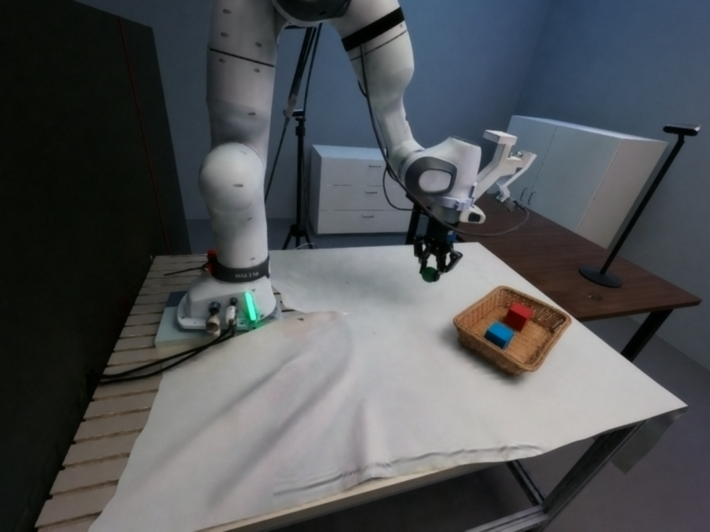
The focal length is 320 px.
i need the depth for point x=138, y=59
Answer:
101.4 cm.
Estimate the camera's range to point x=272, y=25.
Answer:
50.9 cm.
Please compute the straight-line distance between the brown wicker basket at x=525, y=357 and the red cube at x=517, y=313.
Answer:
12.3 cm.
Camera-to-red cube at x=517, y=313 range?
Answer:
85.8 cm.
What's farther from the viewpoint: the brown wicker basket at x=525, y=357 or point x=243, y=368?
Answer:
The brown wicker basket at x=525, y=357.
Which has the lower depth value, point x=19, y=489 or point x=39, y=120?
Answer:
Point x=19, y=489.
